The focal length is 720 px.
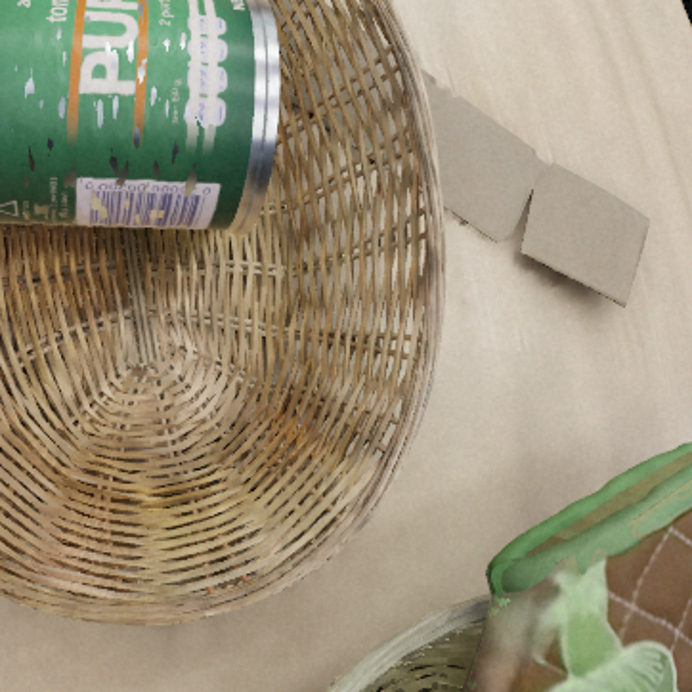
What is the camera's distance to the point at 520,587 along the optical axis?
16.1cm

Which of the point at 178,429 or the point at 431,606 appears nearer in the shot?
the point at 178,429

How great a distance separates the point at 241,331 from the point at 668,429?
0.19 meters

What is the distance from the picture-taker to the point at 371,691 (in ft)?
0.73

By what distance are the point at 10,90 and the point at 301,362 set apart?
0.382ft

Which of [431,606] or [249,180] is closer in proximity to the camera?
[249,180]

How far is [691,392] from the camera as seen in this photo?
293 millimetres

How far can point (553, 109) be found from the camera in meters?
0.28

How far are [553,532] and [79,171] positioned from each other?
0.15 metres

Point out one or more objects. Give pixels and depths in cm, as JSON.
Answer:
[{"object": "wicker basket", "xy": [102, 599], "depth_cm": 15.8}, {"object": "cardboard strip", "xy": [574, 247], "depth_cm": 26.5}]

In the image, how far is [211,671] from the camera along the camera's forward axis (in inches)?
8.32

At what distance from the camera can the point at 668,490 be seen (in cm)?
17.2

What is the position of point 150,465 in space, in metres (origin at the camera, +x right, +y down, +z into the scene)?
(-0.057, 0.036, 0.205)

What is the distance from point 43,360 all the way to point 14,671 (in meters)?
0.10

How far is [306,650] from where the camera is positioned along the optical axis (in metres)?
0.22

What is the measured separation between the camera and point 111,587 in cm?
16.2

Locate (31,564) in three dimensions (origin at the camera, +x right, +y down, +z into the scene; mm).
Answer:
(-71, 53, 152)

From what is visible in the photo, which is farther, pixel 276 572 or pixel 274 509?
pixel 274 509
